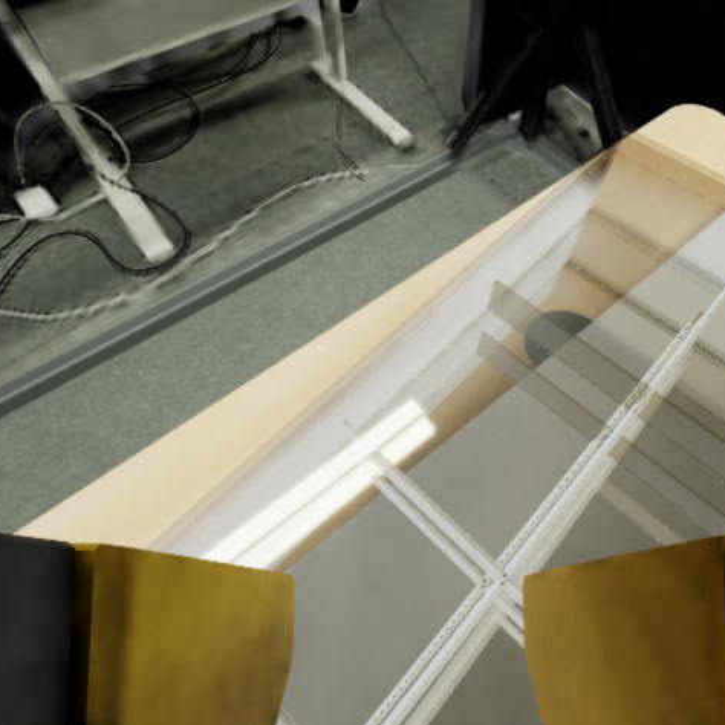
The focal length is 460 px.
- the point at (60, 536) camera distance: 22 cm.
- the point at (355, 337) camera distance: 27 cm.
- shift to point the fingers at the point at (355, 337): Left: 3 cm and up: 7 cm.
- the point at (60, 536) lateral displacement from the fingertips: Left: 17 cm.
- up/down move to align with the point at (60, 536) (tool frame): Down: 3 cm.
